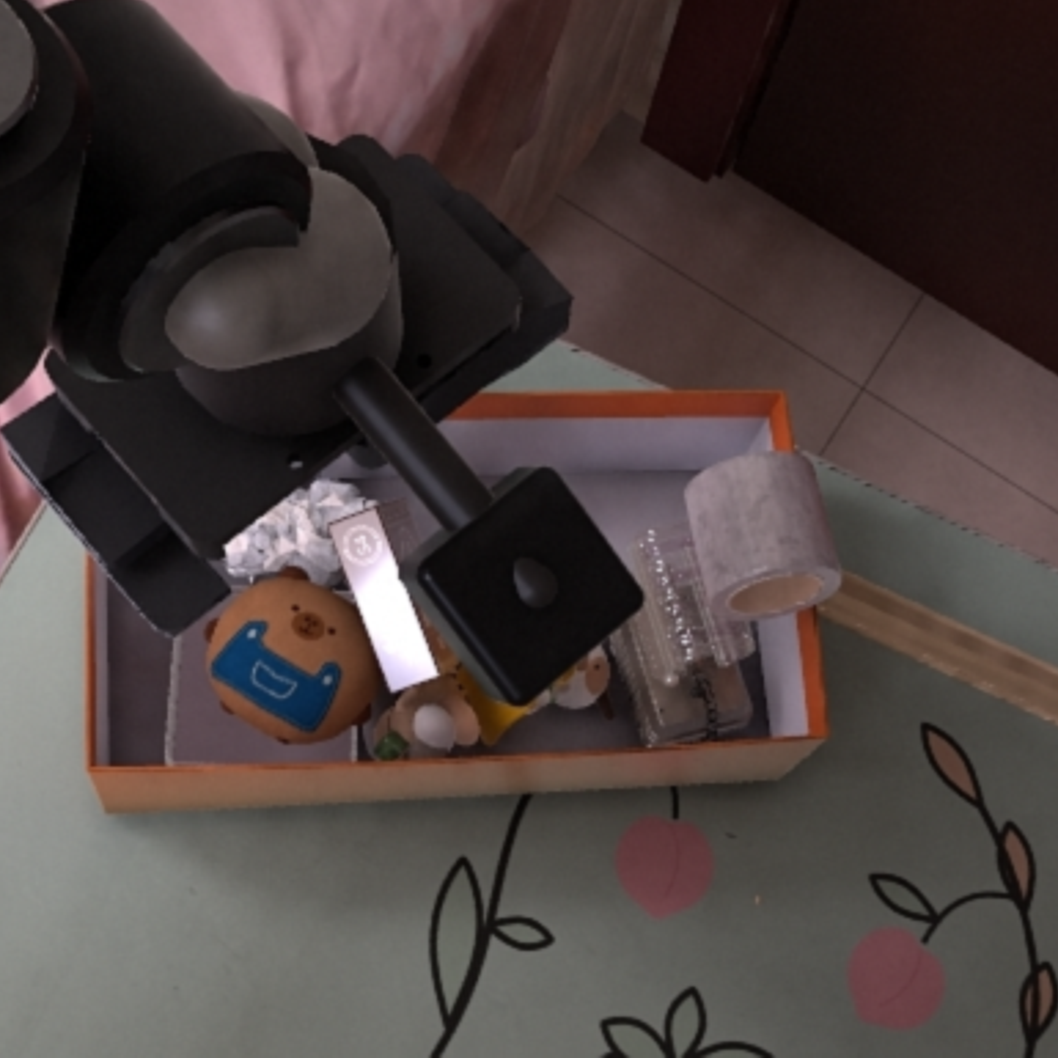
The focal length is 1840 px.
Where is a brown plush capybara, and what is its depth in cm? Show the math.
Pixel: (287, 622)
Edge pixels: (256, 582), (326, 741)
Span in the image = √((326 - 256)² + (741 - 582)²) = 174 px
Actual span ≈ 5.9 cm
Distance = focal length × actual span / span in the image = 1840 × 5.9 / 174 = 62.4 cm
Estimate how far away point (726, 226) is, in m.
1.414
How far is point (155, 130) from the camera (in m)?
0.324
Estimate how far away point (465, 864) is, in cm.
65.6
